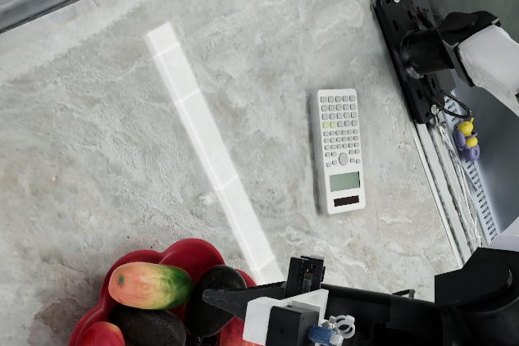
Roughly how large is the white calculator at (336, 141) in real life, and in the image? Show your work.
Physical size ~ 16.6 cm
Edge pixels: (332, 89), (343, 212)
Size in the image = sqrt((343 - 332)**2 + (212 - 89)**2) = 123 px
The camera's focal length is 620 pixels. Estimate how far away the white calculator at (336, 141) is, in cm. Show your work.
Depth = focal length * physical size / size in the image = 620 * 16.6 / 123 = 83.7 cm
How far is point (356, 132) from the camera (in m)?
0.859
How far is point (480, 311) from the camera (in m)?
0.461
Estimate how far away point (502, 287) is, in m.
0.458
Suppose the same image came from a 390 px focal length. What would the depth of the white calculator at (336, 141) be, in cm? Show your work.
Depth = focal length * physical size / size in the image = 390 * 16.6 / 123 = 52.6 cm
